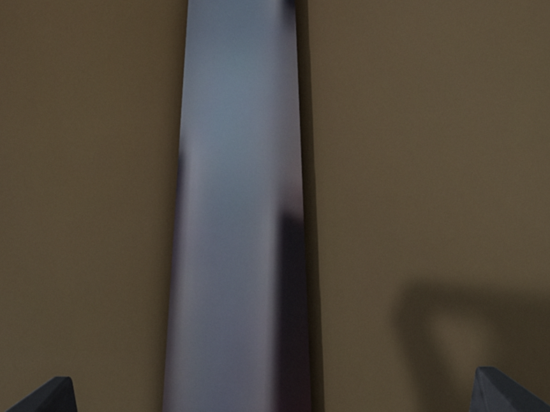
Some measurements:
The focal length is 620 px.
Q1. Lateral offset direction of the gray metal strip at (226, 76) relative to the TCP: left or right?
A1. left

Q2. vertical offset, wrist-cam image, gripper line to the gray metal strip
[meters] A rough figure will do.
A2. up: 0.02

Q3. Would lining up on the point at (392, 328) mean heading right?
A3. Yes

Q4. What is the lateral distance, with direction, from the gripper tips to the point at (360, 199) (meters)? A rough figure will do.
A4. right: 0.03

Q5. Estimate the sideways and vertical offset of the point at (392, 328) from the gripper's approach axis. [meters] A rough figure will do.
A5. right: 0.04, down: 0.05

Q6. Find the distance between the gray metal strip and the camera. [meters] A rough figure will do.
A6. 0.23

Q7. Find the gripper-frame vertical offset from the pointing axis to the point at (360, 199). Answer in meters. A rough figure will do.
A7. down: 0.02

